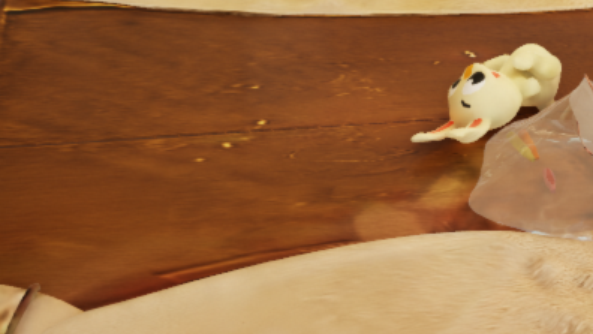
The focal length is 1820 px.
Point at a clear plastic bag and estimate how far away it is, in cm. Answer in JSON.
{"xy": [559, 178], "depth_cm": 134.5}
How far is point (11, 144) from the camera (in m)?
1.458
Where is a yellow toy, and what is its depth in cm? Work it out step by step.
Pixel: (494, 87)
Opposite edges: (469, 66), (497, 127)
Size in pixels = sqrt((497 - 469)^2 + (127 - 66)^2) = 67 px
Real size ≈ 5.4 cm
Distance from the camera = focal length * real size / size in pixels = 1820 * 5.4 / 67 = 146.7 cm
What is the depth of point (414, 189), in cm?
139.8
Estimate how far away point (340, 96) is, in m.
1.499
